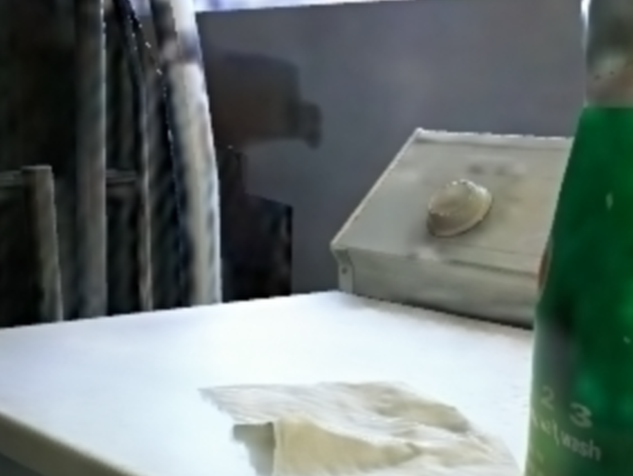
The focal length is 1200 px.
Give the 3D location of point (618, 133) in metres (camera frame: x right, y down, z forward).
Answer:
(0.115, -0.040, 0.472)

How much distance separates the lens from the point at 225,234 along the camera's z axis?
70.66 inches

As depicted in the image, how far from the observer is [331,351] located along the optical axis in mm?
977

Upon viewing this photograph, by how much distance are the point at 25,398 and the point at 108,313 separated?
0.72 m

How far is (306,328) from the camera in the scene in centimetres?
105.8

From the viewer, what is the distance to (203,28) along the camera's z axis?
201.4 centimetres

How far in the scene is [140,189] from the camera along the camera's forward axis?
1428 mm

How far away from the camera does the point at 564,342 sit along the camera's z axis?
1.567ft

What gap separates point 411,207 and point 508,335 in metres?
0.21

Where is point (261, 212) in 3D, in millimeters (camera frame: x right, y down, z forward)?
(-85, -39, 1840)

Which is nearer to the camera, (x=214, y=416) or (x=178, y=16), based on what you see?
(x=214, y=416)

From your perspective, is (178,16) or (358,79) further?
(358,79)

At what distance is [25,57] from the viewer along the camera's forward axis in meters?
1.38

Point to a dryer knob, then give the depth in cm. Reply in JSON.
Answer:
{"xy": [463, 214], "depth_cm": 113.9}

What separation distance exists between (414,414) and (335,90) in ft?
3.54

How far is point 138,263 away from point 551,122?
54.8 centimetres

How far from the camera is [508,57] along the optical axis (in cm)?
157.1

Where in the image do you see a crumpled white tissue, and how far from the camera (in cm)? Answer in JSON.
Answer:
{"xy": [344, 438], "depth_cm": 67.1}

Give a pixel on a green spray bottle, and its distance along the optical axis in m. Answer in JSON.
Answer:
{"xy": [631, 351], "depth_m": 0.442}

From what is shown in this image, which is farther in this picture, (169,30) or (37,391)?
(169,30)
